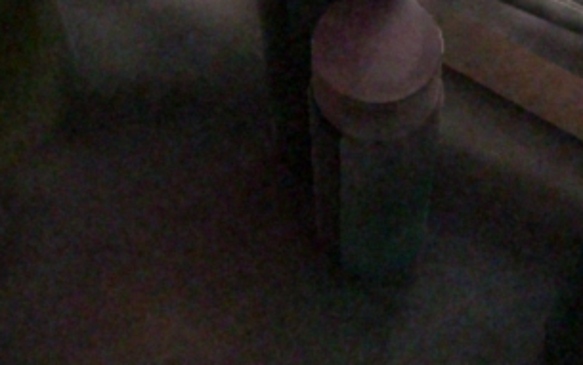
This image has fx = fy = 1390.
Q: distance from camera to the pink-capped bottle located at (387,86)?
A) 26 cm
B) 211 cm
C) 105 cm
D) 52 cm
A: A) 26 cm
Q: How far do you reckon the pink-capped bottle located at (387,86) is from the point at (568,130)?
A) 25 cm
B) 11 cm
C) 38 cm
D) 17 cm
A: B) 11 cm
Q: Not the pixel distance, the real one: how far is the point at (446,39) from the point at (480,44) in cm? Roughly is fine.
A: 1 cm
